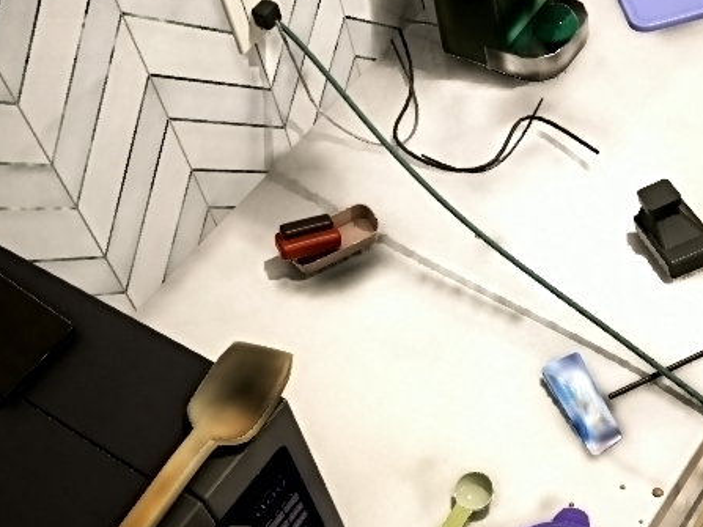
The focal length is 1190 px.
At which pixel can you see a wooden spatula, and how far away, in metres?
(238,409), 0.905 metres

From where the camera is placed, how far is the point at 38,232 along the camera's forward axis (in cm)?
128.2

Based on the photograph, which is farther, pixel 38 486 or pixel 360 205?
pixel 360 205

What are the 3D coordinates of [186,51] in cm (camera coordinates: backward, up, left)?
(-135.8, 24.0, 18.7)

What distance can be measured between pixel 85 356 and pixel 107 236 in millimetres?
396

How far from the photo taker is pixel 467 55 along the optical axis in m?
1.604

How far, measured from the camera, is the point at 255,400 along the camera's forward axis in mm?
908

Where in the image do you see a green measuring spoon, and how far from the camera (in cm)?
(477, 485), 120.0 cm

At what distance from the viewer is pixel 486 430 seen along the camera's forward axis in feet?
4.086

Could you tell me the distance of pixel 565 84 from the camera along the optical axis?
1.553m

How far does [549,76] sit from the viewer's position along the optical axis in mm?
1556

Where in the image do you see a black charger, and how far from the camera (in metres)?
(688, 238), 1.315 metres

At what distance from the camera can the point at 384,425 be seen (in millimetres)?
1276

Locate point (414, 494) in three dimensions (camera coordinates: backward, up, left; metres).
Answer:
(-1.214, -0.239, -0.065)

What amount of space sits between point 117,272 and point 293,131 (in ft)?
1.048

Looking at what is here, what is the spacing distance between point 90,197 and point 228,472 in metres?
0.529

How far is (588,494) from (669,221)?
1.107ft

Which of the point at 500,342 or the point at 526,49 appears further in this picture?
the point at 526,49

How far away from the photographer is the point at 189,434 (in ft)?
2.953

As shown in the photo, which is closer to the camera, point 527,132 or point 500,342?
point 500,342
